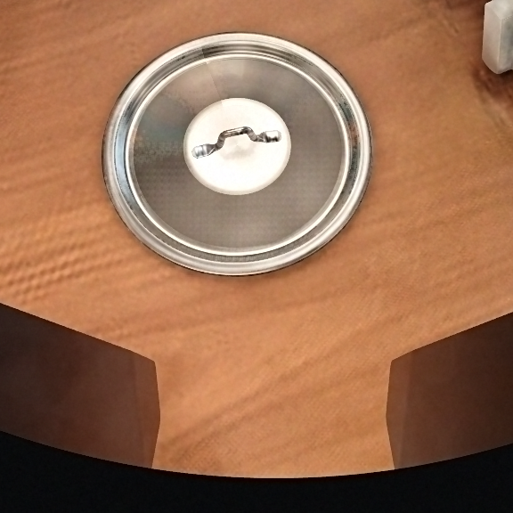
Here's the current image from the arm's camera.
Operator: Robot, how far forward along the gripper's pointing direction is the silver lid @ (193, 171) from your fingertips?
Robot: 168 millimeters
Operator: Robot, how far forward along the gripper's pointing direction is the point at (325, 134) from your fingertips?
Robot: 181 millimeters
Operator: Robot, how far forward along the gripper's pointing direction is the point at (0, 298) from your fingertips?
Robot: 135 millimeters
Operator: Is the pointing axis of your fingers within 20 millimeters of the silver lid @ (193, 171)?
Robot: No
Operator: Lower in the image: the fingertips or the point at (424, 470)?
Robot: The point at (424, 470)
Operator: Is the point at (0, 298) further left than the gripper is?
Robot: Yes
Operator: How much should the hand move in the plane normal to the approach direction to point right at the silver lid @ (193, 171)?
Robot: Left 30 millimeters, down 39 millimeters
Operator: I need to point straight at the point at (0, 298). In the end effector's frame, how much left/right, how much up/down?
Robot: Left 96 millimeters, down 73 millimeters
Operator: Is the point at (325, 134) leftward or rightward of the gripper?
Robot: Right
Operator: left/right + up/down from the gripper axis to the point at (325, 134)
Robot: Right 19 millimeters, down 30 millimeters
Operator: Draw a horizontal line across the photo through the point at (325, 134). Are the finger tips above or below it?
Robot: Below
